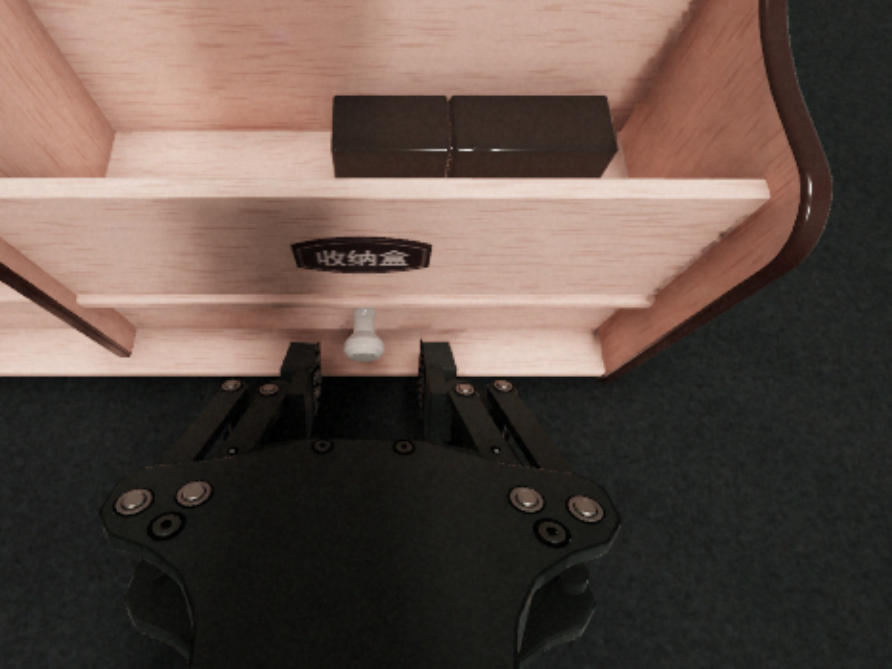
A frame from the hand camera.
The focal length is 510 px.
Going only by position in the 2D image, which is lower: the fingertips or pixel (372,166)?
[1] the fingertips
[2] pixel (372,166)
[1]
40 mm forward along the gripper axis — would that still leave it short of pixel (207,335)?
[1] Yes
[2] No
[2]
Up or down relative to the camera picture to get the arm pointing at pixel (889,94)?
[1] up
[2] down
[1]
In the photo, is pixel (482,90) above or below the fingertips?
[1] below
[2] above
[2]
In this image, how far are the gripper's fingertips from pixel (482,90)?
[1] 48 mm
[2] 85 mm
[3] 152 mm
[2]
